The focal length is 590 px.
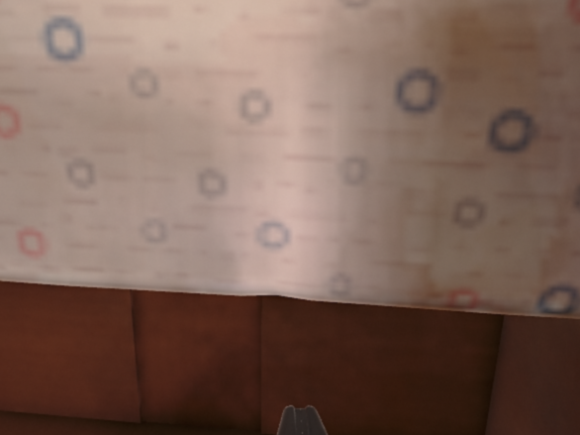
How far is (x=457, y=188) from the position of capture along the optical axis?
131mm

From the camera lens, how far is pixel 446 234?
0.442ft

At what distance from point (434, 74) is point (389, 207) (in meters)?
0.03

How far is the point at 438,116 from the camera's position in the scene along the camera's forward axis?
0.415 ft

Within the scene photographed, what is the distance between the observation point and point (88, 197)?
0.14 meters

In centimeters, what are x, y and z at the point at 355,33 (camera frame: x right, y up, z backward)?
(1.4, 3.8, -12.3)

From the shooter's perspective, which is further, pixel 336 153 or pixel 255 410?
pixel 255 410

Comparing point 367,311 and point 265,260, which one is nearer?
point 265,260

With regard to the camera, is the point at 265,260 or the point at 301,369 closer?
the point at 265,260

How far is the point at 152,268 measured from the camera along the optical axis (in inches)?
5.68

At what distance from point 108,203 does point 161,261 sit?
19mm

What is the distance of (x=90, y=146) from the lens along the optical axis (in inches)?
5.30

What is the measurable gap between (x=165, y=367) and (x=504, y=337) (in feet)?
0.62

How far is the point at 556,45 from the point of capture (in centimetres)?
12.0

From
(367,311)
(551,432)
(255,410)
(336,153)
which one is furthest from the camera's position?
(255,410)

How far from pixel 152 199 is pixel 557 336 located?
0.18 metres

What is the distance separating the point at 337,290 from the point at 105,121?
0.221ft

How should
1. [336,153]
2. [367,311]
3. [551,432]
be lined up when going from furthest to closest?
[367,311], [551,432], [336,153]

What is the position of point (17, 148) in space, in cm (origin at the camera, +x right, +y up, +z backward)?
(-6.4, 1.6, -13.6)

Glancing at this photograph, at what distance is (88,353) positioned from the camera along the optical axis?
0.34 metres

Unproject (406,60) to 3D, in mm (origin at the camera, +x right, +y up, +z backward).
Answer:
(24, 32, -124)

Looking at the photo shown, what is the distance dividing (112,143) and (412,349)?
0.23m

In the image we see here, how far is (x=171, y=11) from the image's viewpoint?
12.5 cm
